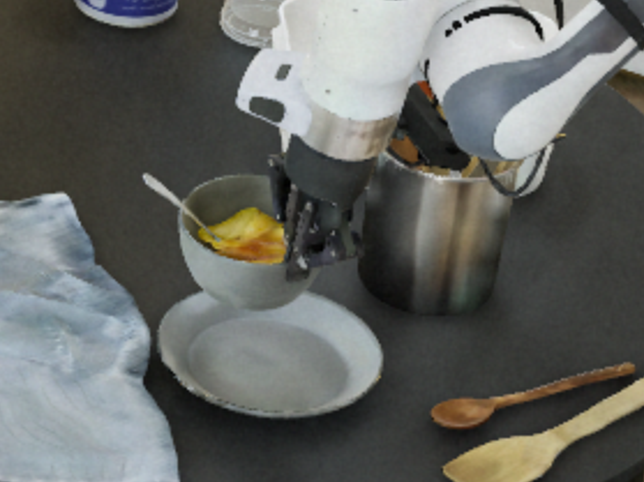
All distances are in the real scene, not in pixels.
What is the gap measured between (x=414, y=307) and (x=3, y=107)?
495 millimetres

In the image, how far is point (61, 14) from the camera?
3300 mm

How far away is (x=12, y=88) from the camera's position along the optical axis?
3.166 m

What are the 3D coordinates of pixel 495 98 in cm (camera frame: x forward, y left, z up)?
(247.8, -13.6, 11.3)

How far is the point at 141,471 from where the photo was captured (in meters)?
2.661

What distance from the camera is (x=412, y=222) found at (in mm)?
2868

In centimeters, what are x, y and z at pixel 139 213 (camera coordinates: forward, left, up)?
(300.6, 17.3, 2.6)

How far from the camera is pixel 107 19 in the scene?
3290 millimetres

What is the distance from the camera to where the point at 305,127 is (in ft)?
8.431

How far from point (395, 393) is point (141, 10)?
2.138ft

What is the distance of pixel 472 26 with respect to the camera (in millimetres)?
2517

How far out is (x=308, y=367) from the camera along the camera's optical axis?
2.824m

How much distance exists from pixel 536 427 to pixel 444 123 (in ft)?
1.052

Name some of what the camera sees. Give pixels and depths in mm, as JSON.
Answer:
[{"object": "grey plate", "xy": [345, 360], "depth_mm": 2839}, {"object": "wooden spoon", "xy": [467, 416], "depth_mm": 2792}, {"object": "wooden spatula", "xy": [502, 476], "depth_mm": 2722}, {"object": "blue grey cloth", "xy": [31, 374], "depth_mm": 2754}, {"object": "grey bowl", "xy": [220, 275], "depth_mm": 2730}]
